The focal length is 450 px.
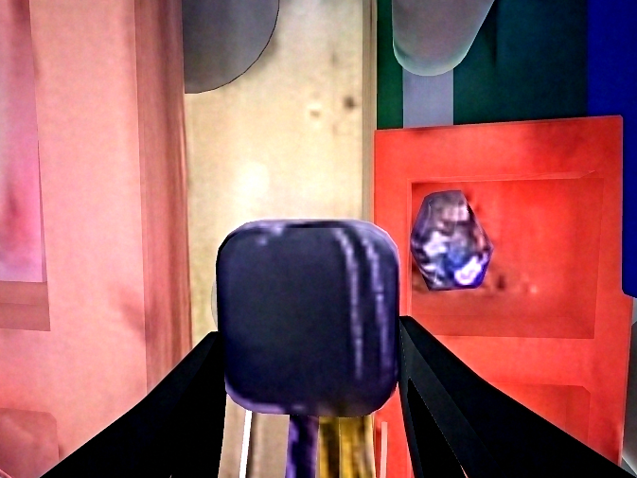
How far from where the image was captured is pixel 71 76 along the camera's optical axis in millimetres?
92

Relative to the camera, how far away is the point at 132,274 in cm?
9.6

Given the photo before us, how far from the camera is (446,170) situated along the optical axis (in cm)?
15.5

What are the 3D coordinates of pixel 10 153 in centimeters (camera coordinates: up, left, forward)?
(2.1, 7.6, 11.1)

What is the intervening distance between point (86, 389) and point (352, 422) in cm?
6.4

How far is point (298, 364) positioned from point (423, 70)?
116mm

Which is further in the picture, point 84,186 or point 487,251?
point 487,251

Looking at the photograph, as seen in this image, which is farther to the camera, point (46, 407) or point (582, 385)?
point (582, 385)

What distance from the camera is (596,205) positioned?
0.501ft

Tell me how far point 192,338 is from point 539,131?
127 millimetres

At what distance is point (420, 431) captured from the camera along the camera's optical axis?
3.79 inches

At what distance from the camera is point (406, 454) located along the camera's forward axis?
0.561 feet

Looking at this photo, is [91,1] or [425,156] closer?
[91,1]

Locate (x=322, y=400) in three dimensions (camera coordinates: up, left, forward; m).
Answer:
(-0.039, -0.001, 0.109)

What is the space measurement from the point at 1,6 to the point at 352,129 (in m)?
0.089

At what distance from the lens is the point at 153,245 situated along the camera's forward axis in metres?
0.099

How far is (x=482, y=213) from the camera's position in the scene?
17.1cm
